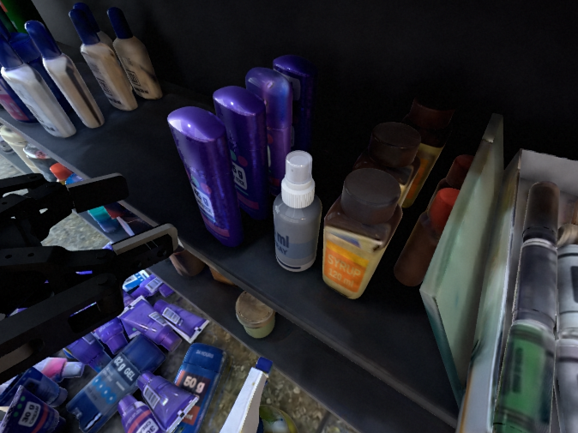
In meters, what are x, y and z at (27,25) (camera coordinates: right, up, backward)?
(-0.312, 0.230, -0.333)

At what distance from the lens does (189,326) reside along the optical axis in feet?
1.527

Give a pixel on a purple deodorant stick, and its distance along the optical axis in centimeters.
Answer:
[222,226], 25.5 centimeters

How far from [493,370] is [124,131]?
0.486 meters

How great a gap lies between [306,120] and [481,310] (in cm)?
22.2

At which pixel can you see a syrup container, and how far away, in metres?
(352,257), 0.191 metres

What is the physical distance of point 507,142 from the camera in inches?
10.94

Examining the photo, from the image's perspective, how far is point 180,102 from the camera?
1.572 feet

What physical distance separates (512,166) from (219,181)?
22.6cm

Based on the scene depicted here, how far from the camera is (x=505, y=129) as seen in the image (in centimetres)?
27.2

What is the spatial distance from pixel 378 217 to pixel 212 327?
409 millimetres

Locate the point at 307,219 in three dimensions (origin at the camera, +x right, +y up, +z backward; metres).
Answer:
(0.014, -0.001, -0.207)

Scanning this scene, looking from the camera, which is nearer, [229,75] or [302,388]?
[302,388]

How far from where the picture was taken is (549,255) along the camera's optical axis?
15.9 centimetres

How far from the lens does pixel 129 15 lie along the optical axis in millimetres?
477

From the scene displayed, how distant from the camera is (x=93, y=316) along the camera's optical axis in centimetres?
15.0

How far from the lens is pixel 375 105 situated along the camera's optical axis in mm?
332

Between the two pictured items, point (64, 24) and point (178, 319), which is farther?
point (64, 24)

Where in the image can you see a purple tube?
(41, 419)

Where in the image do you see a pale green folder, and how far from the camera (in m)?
(445, 309), 0.125 m

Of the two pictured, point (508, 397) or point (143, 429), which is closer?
point (508, 397)
